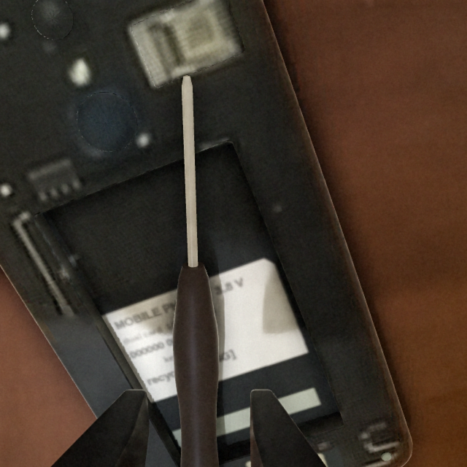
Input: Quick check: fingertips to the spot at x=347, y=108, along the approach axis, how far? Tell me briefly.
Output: The spot at x=347, y=108 is 2.4 centimeters ahead.
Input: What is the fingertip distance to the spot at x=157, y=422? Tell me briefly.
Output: About 2.9 centimeters straight-line.
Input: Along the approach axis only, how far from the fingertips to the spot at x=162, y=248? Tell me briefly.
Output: Approx. 2.0 centimeters.
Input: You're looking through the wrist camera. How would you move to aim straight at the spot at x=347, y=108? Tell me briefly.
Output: The move is 3.0 centimeters right and 5.6 centimeters up.
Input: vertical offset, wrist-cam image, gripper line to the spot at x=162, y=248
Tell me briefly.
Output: Jog 2.7 centimeters up.
